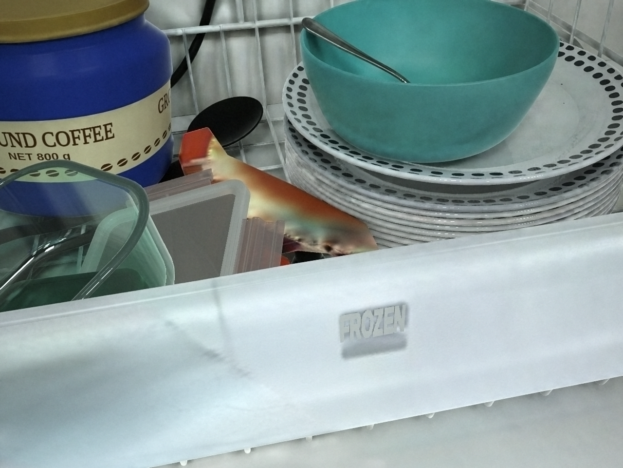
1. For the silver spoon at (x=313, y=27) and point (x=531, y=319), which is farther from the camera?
The silver spoon at (x=313, y=27).
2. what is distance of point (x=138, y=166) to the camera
About 52.7 cm.
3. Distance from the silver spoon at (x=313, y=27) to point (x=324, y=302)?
About 24.7 cm.
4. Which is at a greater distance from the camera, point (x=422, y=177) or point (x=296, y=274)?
Point (x=422, y=177).
